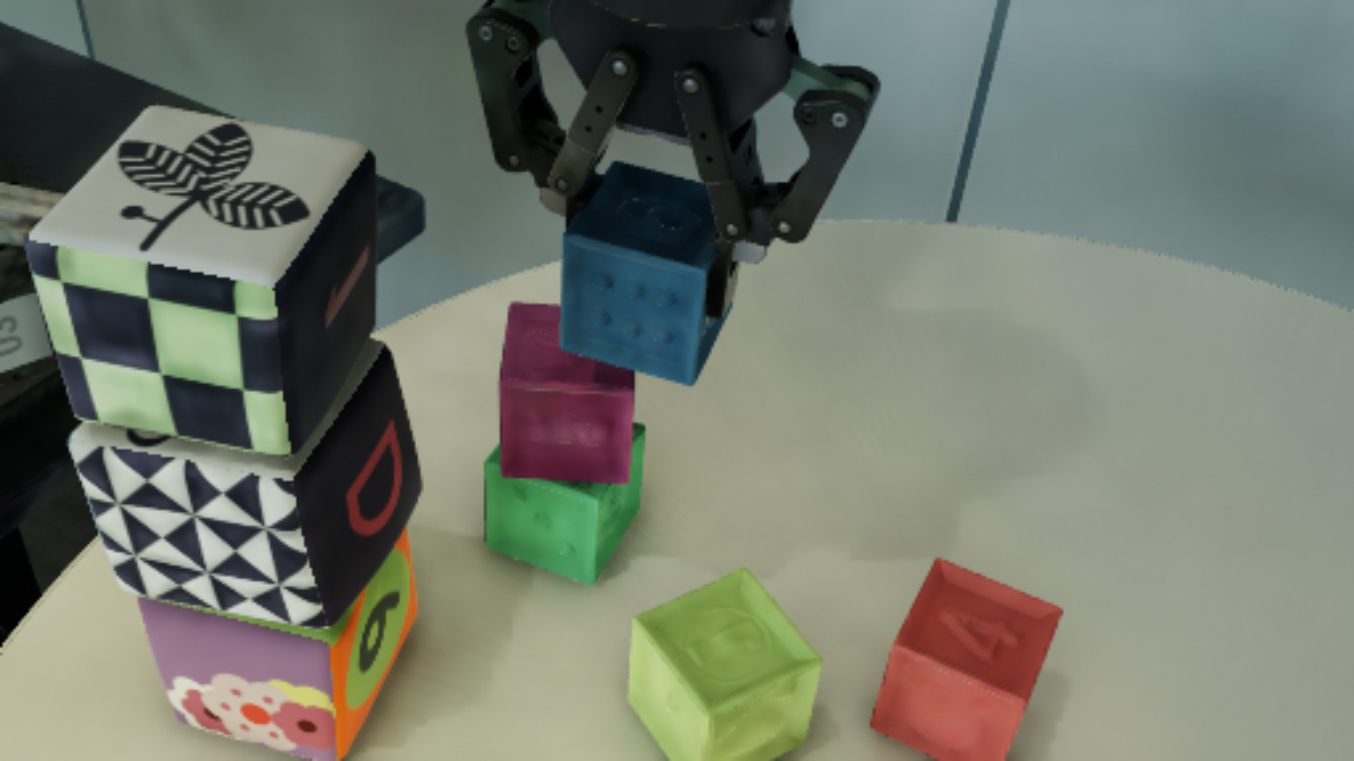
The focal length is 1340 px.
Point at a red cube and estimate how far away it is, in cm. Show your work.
Pixel: (985, 648)
Edge pixels: (894, 640), (1031, 696)
Size in the image = √((1031 - 894)² + (696 - 640)²) = 148 px
Real size ≈ 5.5 cm
Depth = focal length · real size / size in the image = 1340 · 5.5 / 148 = 49.8 cm
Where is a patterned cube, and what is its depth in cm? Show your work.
Pixel: (136, 284)
Edge pixels: (23, 244), (375, 309)
Size in the image = √((375 - 23)² + (309 - 244)²) = 358 px
Real size ≈ 11.0 cm
Depth = focal length · real size / size in the image = 1340 · 11.0 / 358 = 41.2 cm
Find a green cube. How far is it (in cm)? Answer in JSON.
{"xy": [543, 532], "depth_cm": 59.9}
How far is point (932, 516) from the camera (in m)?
0.653
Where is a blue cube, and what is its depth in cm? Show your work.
Pixel: (659, 262)
Edge pixels: (622, 366), (673, 174)
Size in the image = √((673 - 622)² + (366 - 174)²) = 199 px
Real size ≈ 7.6 cm
Depth = focal length · real size / size in the image = 1340 · 7.6 / 199 = 51.2 cm
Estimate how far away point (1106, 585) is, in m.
0.627
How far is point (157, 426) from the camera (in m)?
0.419
